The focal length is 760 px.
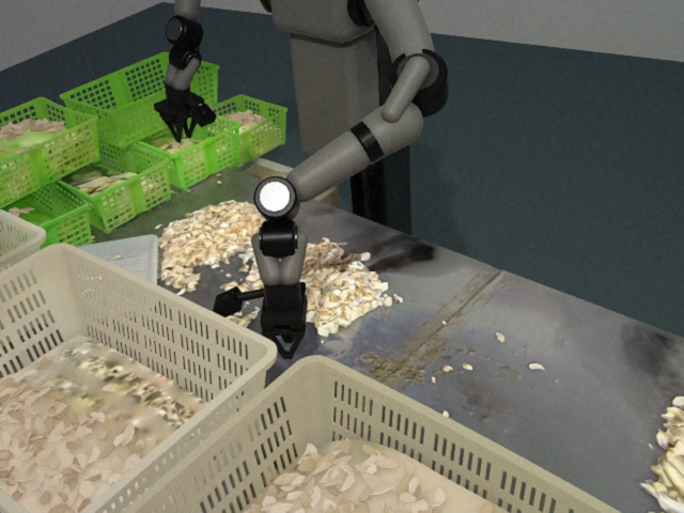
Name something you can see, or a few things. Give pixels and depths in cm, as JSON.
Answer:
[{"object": "green basket", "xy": [210, 141], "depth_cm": 180.2}, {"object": "white crate", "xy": [73, 319], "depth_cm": 135.6}]

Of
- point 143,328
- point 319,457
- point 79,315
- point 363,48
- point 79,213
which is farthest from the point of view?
point 79,213

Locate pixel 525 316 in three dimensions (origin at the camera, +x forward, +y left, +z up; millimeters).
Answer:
(1355, -325, -107)

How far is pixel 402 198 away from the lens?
1808 mm

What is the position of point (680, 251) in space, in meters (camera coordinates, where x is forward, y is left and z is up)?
(2.701, -1.194, 0.017)

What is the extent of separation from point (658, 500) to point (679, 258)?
6.048ft

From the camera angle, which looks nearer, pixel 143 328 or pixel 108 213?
pixel 143 328

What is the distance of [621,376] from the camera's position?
1217 mm

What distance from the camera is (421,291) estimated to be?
1439 millimetres

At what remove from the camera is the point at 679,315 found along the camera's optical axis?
241.9cm

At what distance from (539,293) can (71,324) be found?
2.778 ft

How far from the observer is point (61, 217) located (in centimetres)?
156.1

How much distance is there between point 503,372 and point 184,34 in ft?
3.239

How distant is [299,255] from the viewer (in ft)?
3.796

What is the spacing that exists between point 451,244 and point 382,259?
1350mm

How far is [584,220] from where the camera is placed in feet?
9.547

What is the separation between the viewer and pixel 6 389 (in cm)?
122.7

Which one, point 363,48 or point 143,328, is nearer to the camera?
point 143,328
